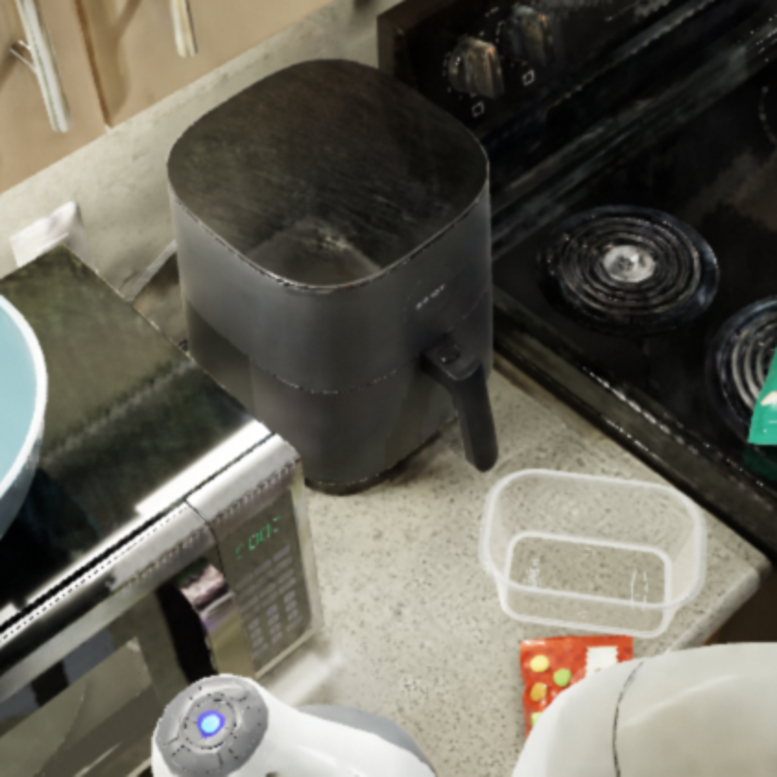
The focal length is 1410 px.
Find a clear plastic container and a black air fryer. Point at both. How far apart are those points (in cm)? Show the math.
Clear plastic container: at (545, 561), depth ~ 132.7 cm
Black air fryer: at (307, 334), depth ~ 122.2 cm
Difference in the image plane ~ 30.4 cm
Depth difference = 132.7 - 122.2 = 10.5 cm
Straight-line distance = sqrt(difference in the image plane**2 + depth difference**2) = sqrt(30.4**2 + 10.5**2) = 32.2 cm
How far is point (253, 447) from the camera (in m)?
1.08
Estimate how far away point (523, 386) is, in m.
1.47
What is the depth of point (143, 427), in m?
1.10
